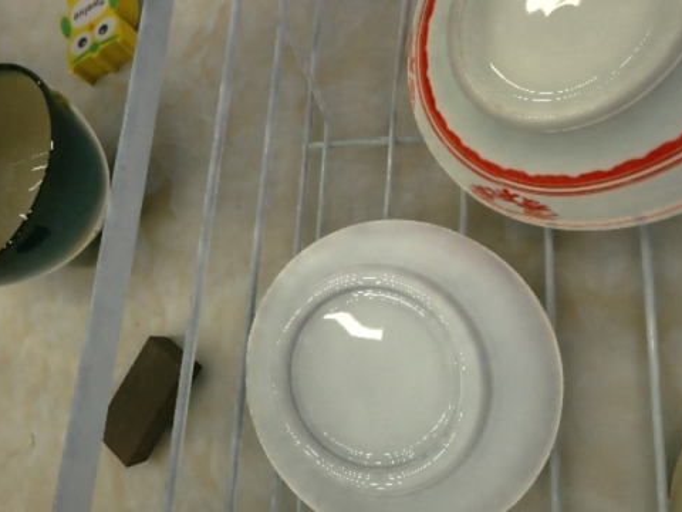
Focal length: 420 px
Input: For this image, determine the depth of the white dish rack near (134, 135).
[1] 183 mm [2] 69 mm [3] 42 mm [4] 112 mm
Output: [4]
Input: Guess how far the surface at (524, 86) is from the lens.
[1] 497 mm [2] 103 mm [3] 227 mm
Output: [2]
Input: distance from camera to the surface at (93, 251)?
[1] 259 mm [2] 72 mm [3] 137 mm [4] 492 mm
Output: [1]
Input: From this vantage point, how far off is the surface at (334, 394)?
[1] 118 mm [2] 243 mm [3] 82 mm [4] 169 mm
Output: [1]
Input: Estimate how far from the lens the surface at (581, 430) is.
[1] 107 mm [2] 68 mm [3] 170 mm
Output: [3]
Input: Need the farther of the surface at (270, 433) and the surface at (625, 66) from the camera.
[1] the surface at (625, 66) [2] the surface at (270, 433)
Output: [2]
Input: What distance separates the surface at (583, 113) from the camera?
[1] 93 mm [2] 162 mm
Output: [1]
